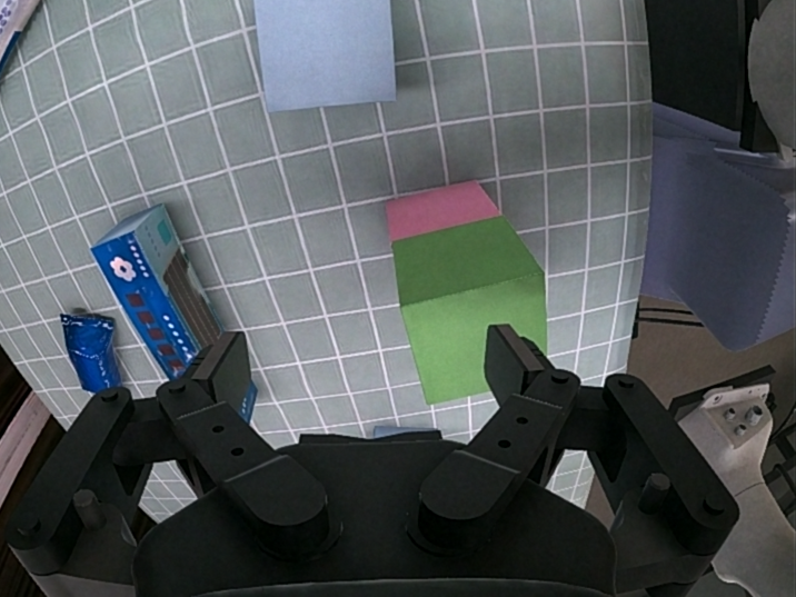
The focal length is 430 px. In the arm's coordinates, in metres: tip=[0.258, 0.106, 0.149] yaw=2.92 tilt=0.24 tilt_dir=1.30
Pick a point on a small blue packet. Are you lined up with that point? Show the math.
Small blue packet: pixel (79, 338)
Going straight down, the gripper lands at: (365, 183)
Offset right in the image ≈ -0.285 m
Offset up in the image ≈ -0.129 m
Image right, in the arm's axes = (cos(yaw), sin(yaw)) = (cos(2.92), sin(2.92)) = (-0.976, 0.220)
Image up, in the arm's axes = (-sin(yaw), cos(yaw)) = (-0.220, -0.976)
Move = offset right × image right + offset up × image up = -0.285 × (-0.976, 0.220) + (-0.129) × (-0.220, -0.976) = (0.307, 0.063) m
New position = tip + move = (0.258, 0.106) + (0.307, 0.063) = (0.565, 0.169) m
Distance to move = √(0.307² + 0.063²) = 0.313 m
Lined up (within 0.02 m)? 0.313 ≥ 0.02, so no
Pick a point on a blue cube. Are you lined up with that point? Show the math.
Blue cube: pixel (332, 41)
Going straight down, the gripper lands at: (365, 183)
Offset right in the image ≈ -0.014 m
Offset up in the image ≈ 0.103 m
Image right, in the arm's axes = (cos(yaw), sin(yaw)) = (cos(2.92), sin(2.92)) = (-0.976, 0.220)
Image up, in the arm's axes = (-sin(yaw), cos(yaw)) = (-0.220, -0.976)
Move = offset right × image right + offset up × image up = -0.014 × (-0.976, 0.220) + 0.103 × (-0.220, -0.976) = (-0.009, -0.104) m
New position = tip + move = (0.258, 0.106) + (-0.009, -0.104) = (0.249, 0.002) m
Distance to move = √((-0.009)² + (-0.104)²) = 0.104 m
Lined up (within 0.02 m)? 0.104 ≥ 0.02, so no
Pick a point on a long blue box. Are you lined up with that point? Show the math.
Long blue box: pixel (165, 325)
Going straight down, the gripper lands at: (365, 183)
Offset right in the image ≈ -0.158 m
Offset up in the image ≈ -0.087 m
Image right, in the arm's axes = (cos(yaw), sin(yaw)) = (cos(2.92), sin(2.92)) = (-0.976, 0.220)
Image up, in the arm's axes = (-sin(yaw), cos(yaw)) = (-0.220, -0.976)
Move = offset right × image right + offset up × image up = -0.158 × (-0.976, 0.220) + (-0.087) × (-0.220, -0.976) = (0.173, 0.050) m
New position = tip + move = (0.258, 0.106) + (0.173, 0.050) = (0.431, 0.156) m
Distance to move = √(0.173² + 0.050²) = 0.180 m
Lined up (within 0.02 m)? 0.180 ≥ 0.02, so no
